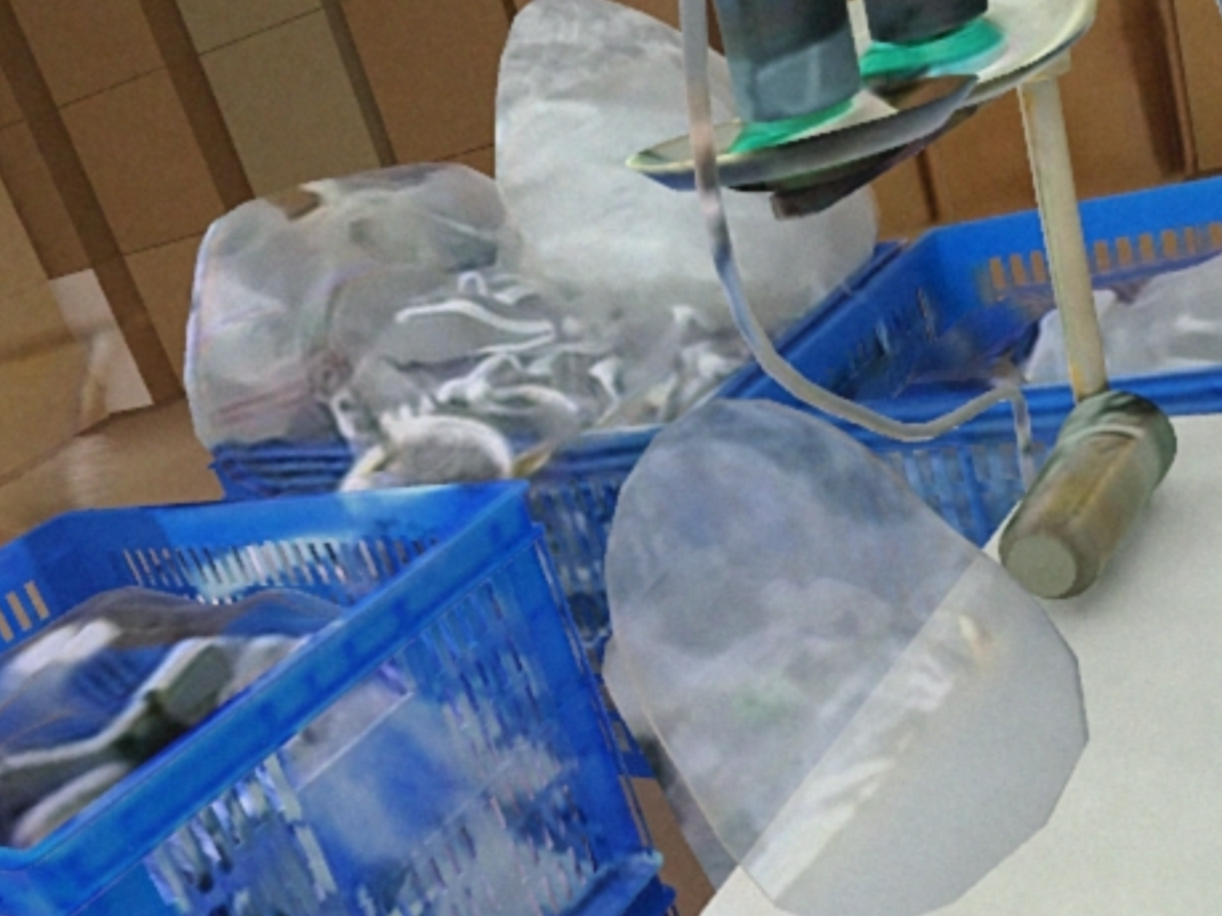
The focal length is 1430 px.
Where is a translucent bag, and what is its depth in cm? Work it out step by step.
Location: (869, 659)
Edges: (647, 447), (998, 863)
Span in the image = sqrt((998 - 647)**2 + (863 - 447)**2) = 544 px
Real span ~ 17.1 cm
Depth = focal length * real span / span in the image = 1430 * 17.1 / 544 = 45.0 cm
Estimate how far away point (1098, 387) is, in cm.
68.8
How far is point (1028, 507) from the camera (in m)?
0.575
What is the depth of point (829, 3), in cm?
43.1
